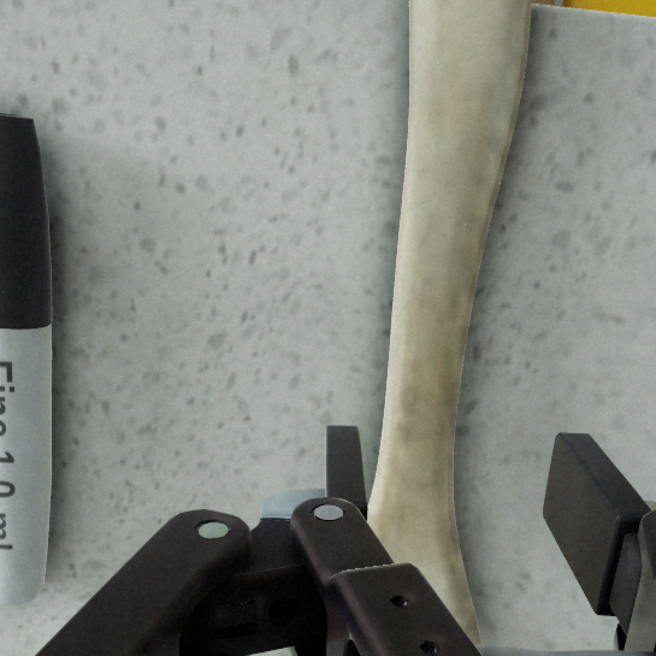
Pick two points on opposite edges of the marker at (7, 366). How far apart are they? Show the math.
Actual size: about 13.6 cm
Edge pixels: (2, 113), (13, 605)
Size in pixels = sqrt((13 - 2)^2 + (605 - 113)^2) = 492 px
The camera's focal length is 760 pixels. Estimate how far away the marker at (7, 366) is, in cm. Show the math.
Distance = focal length * actual size / size in pixels = 760 * 13.6 / 492 = 21.0 cm
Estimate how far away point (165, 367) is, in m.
0.217
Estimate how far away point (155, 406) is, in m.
0.221
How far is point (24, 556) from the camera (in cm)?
22.1
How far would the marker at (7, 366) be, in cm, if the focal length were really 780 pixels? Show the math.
Distance = focal length * actual size / size in pixels = 780 * 13.6 / 492 = 21.6 cm
